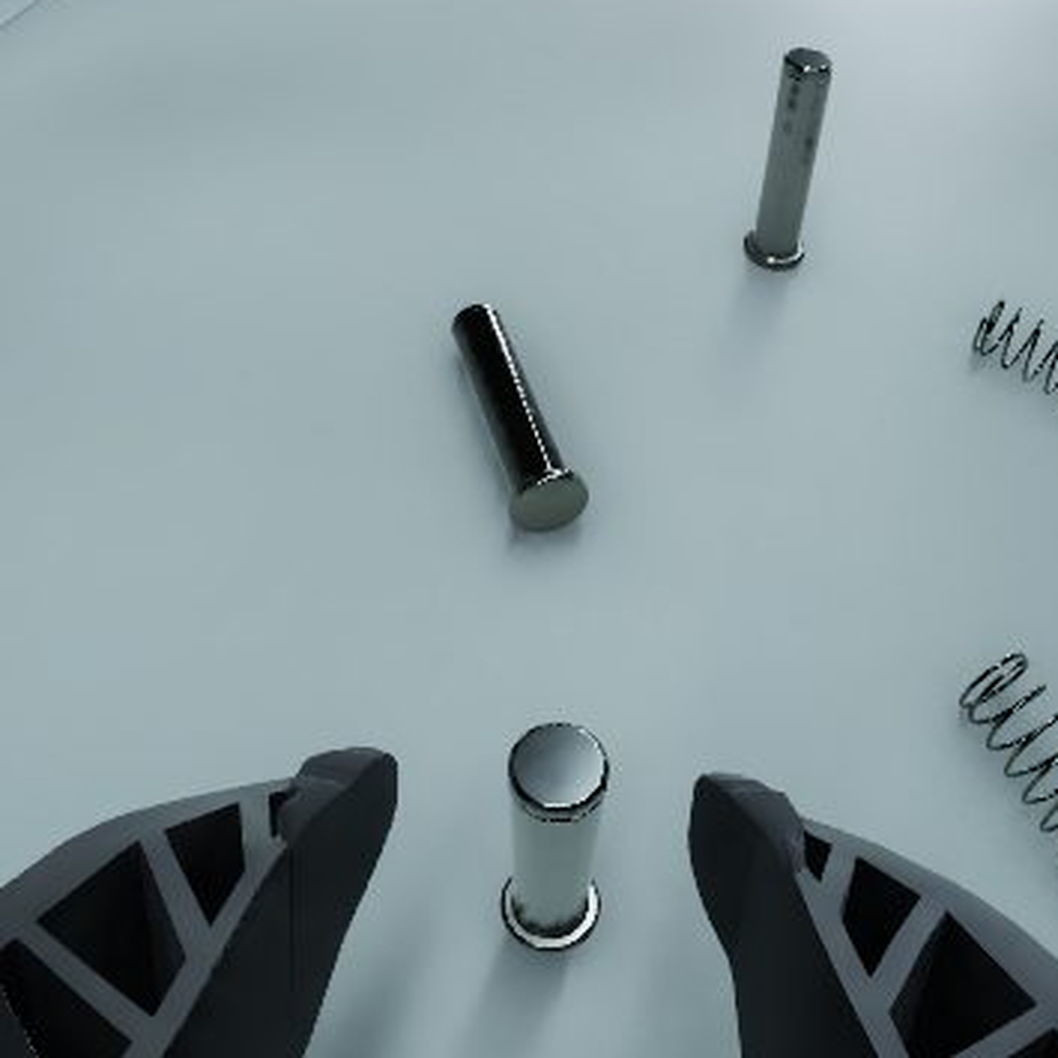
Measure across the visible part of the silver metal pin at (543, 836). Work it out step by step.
True size: about 1.1 cm
Opposite edges: (511, 835), (597, 840)
Size in the image = sqrt((597 - 511)^2 + (840 - 835)^2) = 86 px
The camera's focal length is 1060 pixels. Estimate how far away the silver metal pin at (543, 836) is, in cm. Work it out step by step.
Distance from the camera = focal length * true size / size in the image = 1060 * 1.1 / 86 = 13.6 cm
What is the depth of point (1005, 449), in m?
0.23
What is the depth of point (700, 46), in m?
0.34
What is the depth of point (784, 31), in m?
0.35
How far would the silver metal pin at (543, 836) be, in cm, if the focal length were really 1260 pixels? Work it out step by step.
Distance from the camera = focal length * true size / size in the image = 1260 * 1.1 / 86 = 16.1 cm
